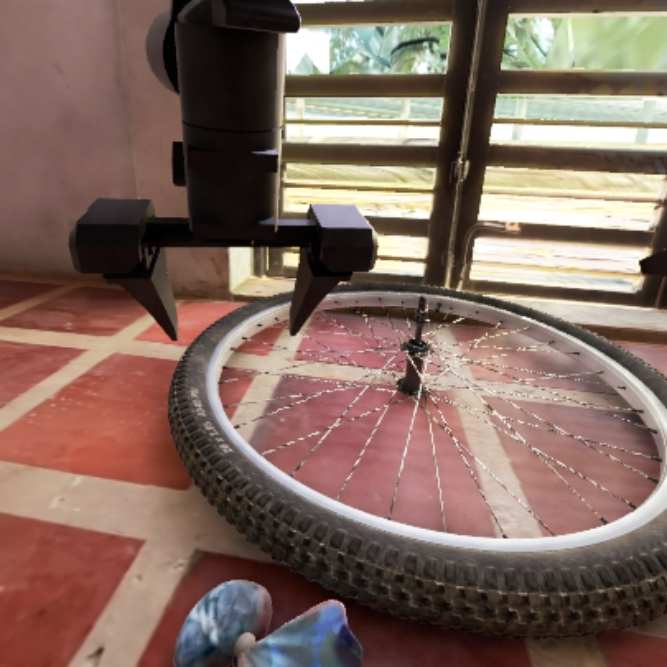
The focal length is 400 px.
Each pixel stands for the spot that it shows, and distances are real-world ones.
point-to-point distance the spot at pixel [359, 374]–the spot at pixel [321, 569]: 35cm
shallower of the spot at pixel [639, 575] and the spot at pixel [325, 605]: The spot at pixel [325, 605]
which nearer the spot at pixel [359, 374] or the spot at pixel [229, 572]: The spot at pixel [229, 572]
